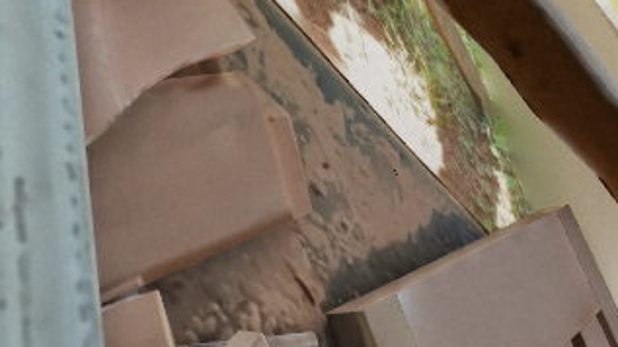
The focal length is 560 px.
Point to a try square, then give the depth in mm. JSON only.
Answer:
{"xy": [43, 112], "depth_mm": 194}

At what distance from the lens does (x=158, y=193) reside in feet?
0.835

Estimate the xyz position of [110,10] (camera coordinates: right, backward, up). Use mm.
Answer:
(-95, -246, 77)

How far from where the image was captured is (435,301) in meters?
0.406

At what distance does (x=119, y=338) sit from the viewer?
0.217m

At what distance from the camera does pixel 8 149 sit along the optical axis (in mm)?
181

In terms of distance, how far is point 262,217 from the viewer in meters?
0.312

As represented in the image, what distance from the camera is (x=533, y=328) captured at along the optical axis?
483 mm

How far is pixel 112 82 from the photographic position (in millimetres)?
228

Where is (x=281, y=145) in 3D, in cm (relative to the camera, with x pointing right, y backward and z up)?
(-2.0, -34.4, 1.9)

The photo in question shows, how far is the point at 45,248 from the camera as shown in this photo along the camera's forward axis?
18.3cm

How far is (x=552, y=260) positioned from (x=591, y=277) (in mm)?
68
